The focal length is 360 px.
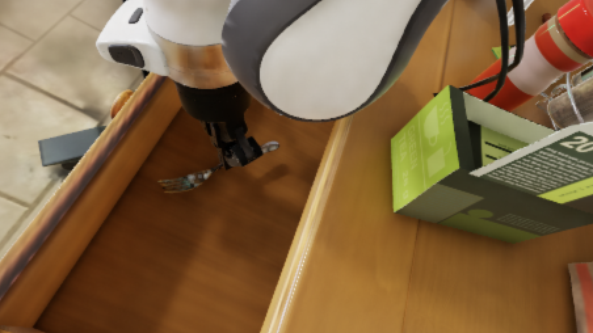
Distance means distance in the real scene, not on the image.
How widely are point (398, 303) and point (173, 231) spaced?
0.31 m

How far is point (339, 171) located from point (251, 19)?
0.494 feet

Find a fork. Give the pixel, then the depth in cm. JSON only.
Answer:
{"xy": [196, 181], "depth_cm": 46.1}

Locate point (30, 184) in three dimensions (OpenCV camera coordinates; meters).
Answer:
(-0.716, 0.046, 0.999)

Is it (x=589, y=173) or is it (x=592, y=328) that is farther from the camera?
(x=592, y=328)

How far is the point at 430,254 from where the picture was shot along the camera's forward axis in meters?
0.29

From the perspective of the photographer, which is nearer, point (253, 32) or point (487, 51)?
point (253, 32)

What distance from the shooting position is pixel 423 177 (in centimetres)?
25.4

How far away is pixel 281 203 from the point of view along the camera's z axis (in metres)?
0.53

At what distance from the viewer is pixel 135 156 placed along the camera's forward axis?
0.43 metres

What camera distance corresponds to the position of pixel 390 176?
302 millimetres

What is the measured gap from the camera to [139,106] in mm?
370

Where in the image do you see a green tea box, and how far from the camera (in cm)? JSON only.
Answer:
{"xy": [509, 167], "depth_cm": 20.5}

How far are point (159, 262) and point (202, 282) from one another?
0.188 feet

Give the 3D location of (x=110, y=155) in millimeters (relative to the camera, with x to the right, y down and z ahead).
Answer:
(-174, -11, 346)

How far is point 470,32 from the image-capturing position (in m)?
0.44

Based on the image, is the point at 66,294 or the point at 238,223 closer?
the point at 66,294

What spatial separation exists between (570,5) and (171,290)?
1.591 feet

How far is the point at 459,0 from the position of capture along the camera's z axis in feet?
1.50
